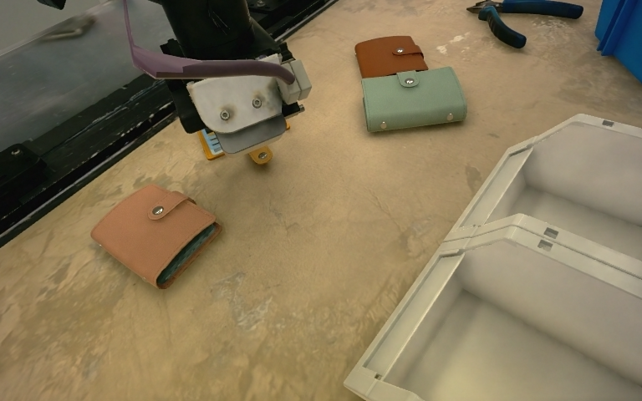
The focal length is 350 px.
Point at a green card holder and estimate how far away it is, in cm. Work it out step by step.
Pixel: (402, 107)
Endpoints: (363, 105), (462, 92)
Size in the image = √((462 - 363)² + (105 - 92)²) = 100 px
True size ≈ 10.6 cm
Depth = focal length × true size / size in the image = 350 × 10.6 / 100 = 37.1 cm
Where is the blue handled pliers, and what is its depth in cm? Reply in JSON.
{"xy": [562, 8], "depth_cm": 49.1}
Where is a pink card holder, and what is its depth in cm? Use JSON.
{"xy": [161, 236], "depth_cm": 31.4}
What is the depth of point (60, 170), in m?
0.435
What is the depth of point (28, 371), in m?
0.275
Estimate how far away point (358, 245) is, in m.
0.305
